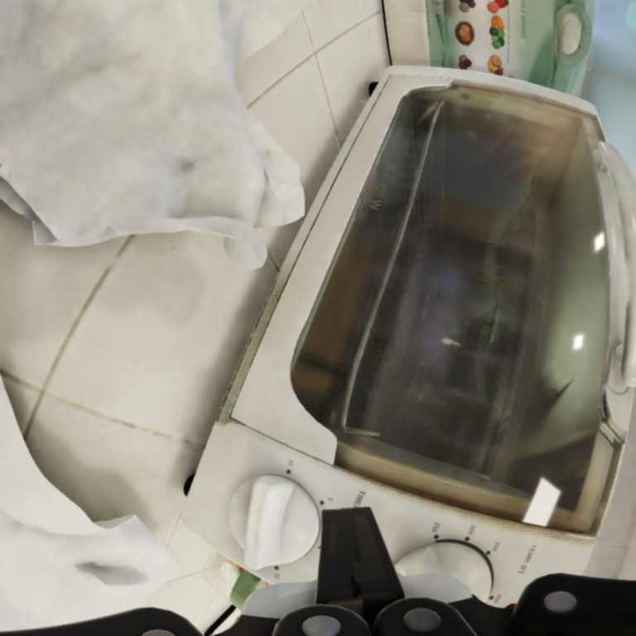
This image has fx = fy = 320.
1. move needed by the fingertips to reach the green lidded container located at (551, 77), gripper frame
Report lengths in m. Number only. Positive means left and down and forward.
[-0.220, -0.303, +0.080]
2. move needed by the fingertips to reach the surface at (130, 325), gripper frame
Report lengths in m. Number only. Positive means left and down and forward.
[+0.077, -0.059, +0.030]
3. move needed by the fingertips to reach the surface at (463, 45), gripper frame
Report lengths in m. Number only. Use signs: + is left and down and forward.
[-0.131, -0.331, +0.093]
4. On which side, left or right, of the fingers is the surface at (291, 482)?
left
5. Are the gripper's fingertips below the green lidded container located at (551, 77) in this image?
yes
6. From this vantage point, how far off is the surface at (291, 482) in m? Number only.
0.117
